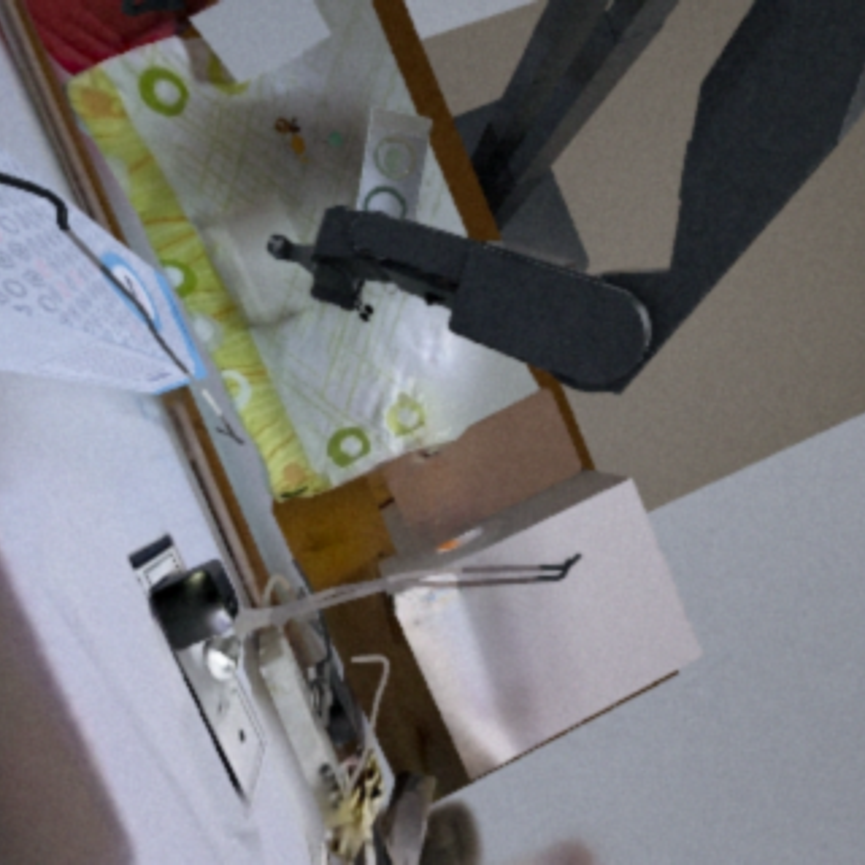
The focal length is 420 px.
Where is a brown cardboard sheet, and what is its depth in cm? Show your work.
Position in the image: (431, 493)
Opposite edges: (381, 515), (567, 428)
Span in pixels = √((567 - 381)² + (515 - 428)²) = 205 px
Actual span ≈ 35.2 cm
Depth = focal length × actual span / span in pixels = 420 × 35.2 / 205 = 72.1 cm
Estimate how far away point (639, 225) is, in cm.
154.7
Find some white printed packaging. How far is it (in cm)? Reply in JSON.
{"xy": [9, 309], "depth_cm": 25.7}
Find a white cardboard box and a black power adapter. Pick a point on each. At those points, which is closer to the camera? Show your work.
White cardboard box: at (412, 182), depth ≈ 71.6 cm
Black power adapter: at (190, 617), depth ≈ 39.7 cm
Comparison: 39.7 < 71.6
Answer: black power adapter
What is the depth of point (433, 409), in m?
0.710
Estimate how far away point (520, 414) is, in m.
0.714
